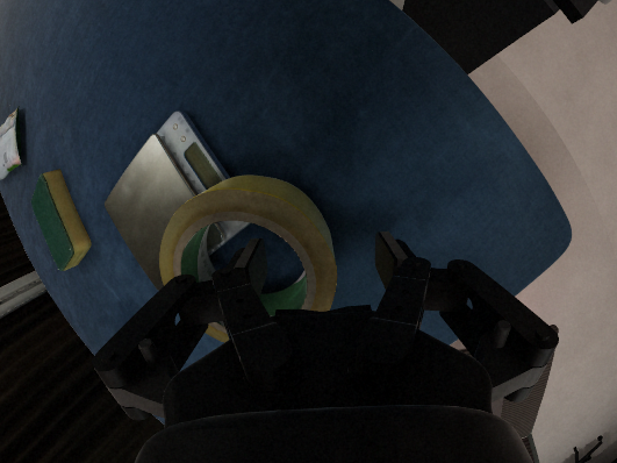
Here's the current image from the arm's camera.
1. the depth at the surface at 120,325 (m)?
0.282 m
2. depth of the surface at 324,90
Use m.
0.162 m
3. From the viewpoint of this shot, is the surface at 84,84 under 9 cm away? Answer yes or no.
no
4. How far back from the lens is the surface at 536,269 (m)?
0.163 m
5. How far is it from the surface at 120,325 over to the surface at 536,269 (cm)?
44.0 cm
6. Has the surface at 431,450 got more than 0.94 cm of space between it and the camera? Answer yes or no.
yes
